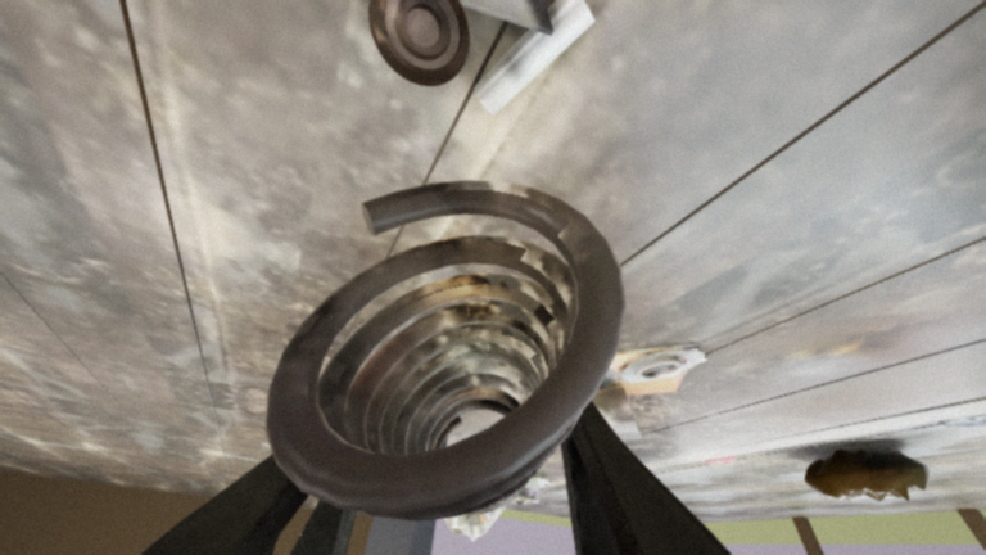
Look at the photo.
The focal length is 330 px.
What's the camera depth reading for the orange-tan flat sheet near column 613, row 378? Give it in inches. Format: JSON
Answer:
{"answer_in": 18.5}
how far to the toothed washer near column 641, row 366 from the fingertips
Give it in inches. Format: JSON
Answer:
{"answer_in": 14.2}
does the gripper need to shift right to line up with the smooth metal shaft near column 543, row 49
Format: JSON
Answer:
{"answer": true}
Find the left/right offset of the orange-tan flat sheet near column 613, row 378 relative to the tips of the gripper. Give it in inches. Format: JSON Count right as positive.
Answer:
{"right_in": 7.0}
